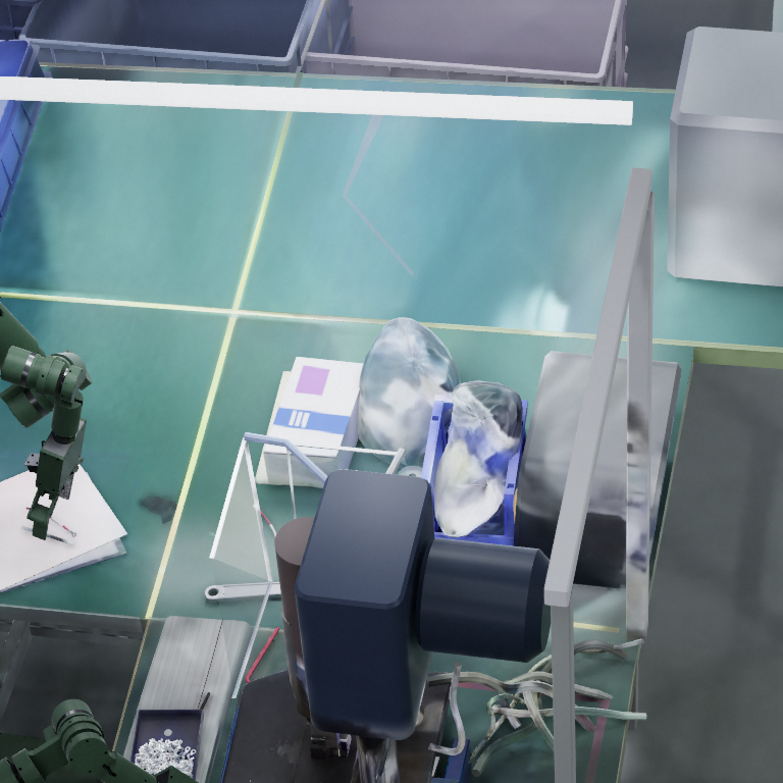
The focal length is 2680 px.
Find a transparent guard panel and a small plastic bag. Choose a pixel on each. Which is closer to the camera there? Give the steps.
Transparent guard panel: pixel (240, 532), depth: about 382.7 cm
Small plastic bag: pixel (483, 435), depth: about 435.7 cm
Compare the depths: 382.7 < 435.7
Closer: transparent guard panel
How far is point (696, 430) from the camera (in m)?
5.656
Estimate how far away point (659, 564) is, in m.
5.397
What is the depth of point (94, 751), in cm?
361.2
